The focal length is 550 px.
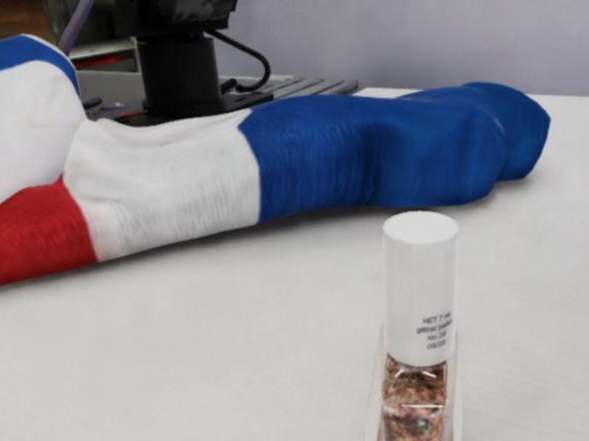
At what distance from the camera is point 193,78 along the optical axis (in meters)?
0.45

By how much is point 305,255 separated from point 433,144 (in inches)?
3.23

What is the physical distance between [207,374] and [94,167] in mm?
122

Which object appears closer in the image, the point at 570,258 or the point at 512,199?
the point at 570,258

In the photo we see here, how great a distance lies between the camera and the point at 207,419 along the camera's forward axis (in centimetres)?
16.0

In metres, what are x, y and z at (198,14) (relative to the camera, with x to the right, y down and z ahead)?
(-0.074, -0.159, 0.432)

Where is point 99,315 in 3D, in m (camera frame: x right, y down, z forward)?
(-0.074, 0.036, 0.215)

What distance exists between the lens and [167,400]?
0.17m

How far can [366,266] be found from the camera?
23.7cm

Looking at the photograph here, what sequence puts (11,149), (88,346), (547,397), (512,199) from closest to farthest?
(547,397)
(88,346)
(11,149)
(512,199)

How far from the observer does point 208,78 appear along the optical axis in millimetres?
460

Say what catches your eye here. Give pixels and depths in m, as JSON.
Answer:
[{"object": "white cylinder", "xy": [409, 279], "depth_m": 0.110}]

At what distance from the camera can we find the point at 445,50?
645mm

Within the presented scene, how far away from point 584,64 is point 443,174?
0.42m

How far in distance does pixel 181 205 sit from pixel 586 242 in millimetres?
183

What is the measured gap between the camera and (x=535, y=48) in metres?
0.60

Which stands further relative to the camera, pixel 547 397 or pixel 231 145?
pixel 231 145

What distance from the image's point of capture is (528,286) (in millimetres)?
213
